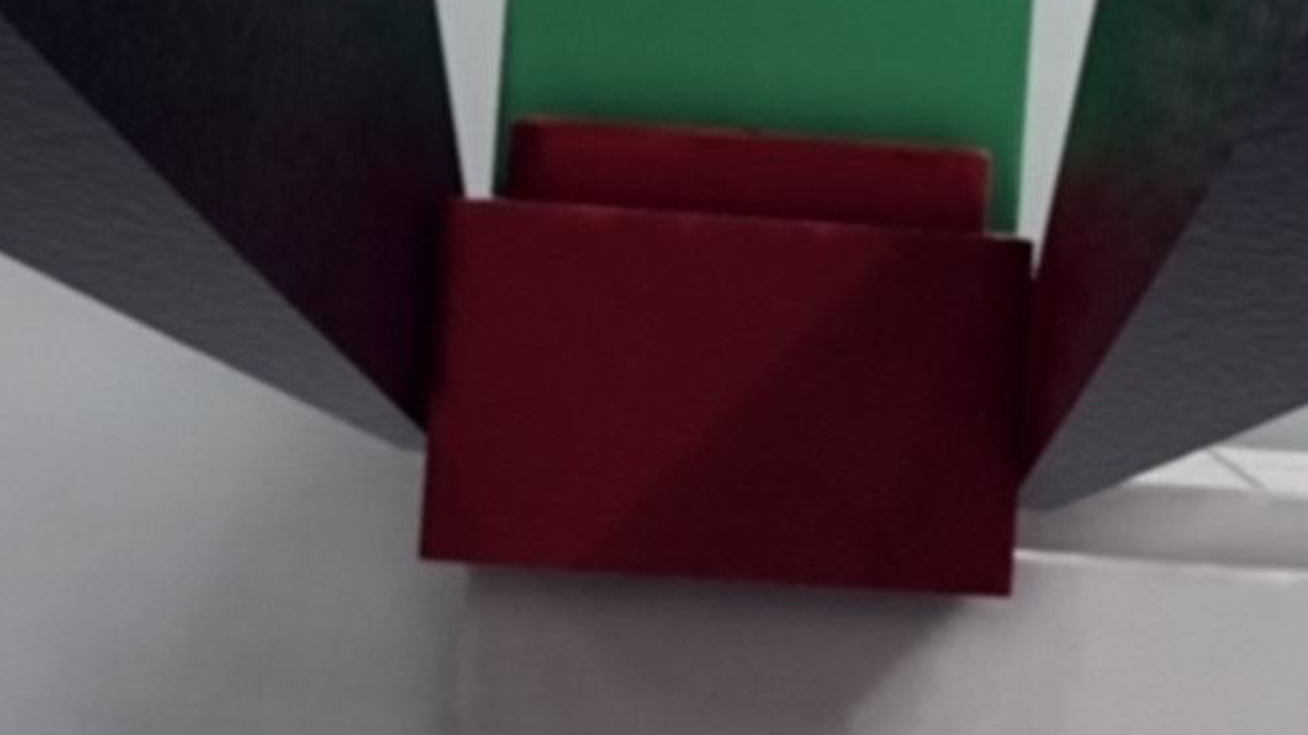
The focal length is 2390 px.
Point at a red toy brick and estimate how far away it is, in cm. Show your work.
Location: (839, 312)
Edges: (434, 335), (1026, 373)
Span in the image = sqrt((1026 - 434)^2 + (373 - 335)^2) = 593 px
Real span ≈ 3.1 cm
Distance from the camera = focal length * real span / span in the image = 2390 * 3.1 / 593 = 12.5 cm
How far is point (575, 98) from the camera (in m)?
0.141
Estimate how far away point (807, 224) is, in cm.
12.6
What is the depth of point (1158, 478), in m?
0.149
